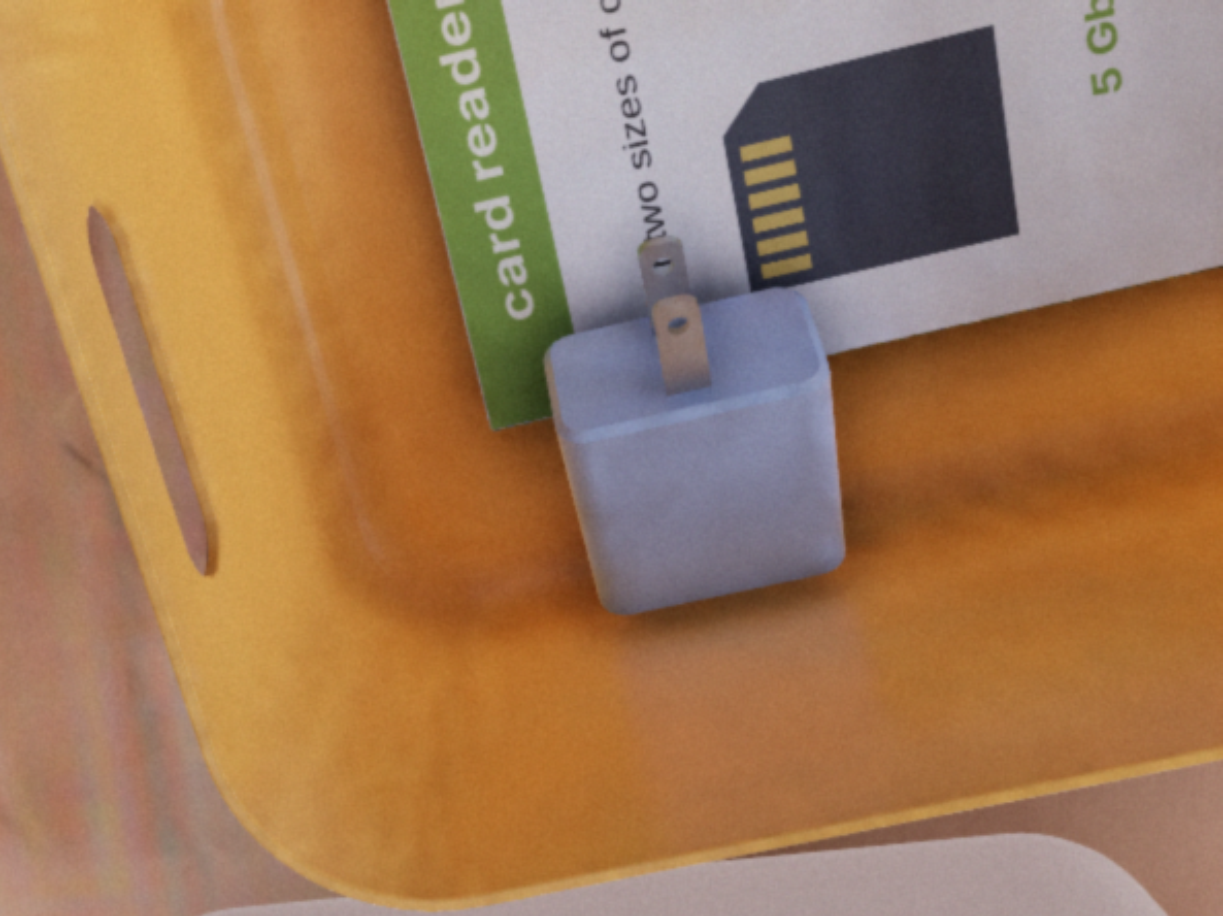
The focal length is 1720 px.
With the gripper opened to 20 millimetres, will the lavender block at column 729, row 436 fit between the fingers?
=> Nope.
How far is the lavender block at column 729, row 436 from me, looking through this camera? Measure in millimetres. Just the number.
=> 238
